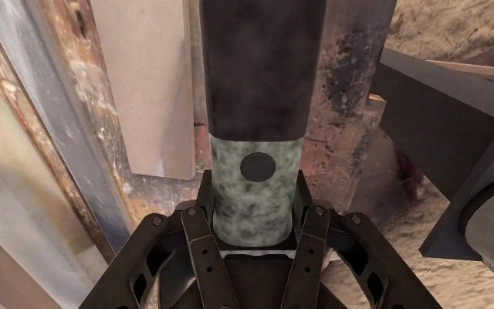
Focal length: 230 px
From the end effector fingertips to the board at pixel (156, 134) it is 11 centimetres.
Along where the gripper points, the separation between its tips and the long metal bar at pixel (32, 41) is 8 centimetres.
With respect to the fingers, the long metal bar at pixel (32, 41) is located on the left.
